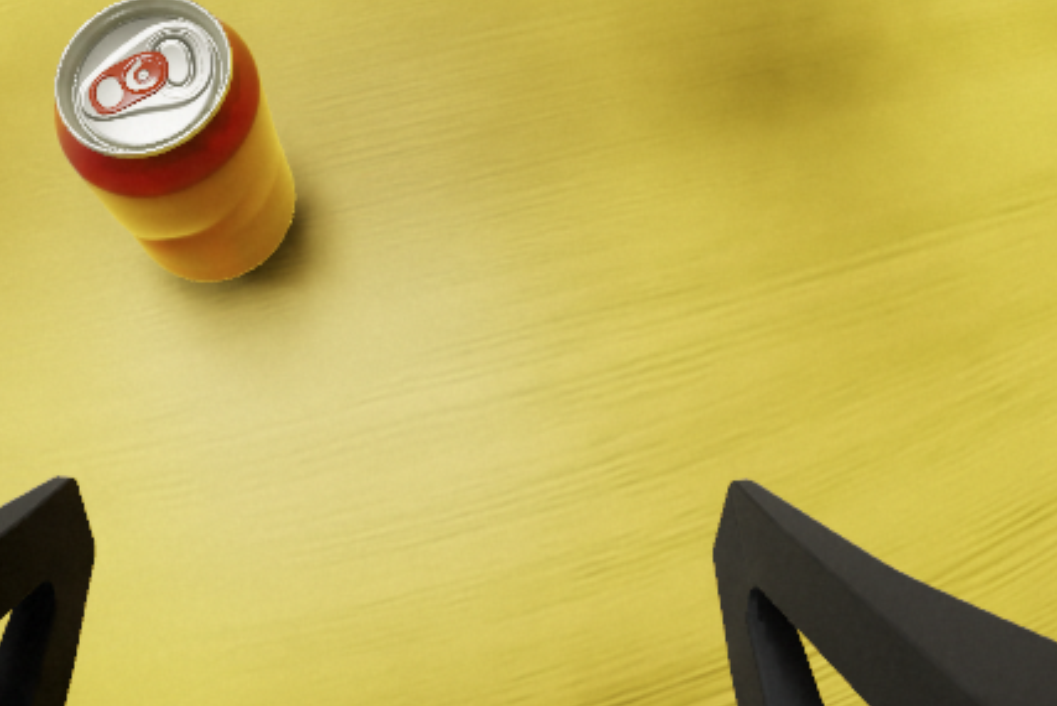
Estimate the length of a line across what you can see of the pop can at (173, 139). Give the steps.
Physical span ≈ 6.2 cm
Edges: (76, 172), (269, 108)
Apparent span = √((269 − 76)² + (172 − 108)²) = 203 px
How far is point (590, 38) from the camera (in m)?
0.380
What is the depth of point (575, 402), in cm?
32.9
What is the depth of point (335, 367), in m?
0.335
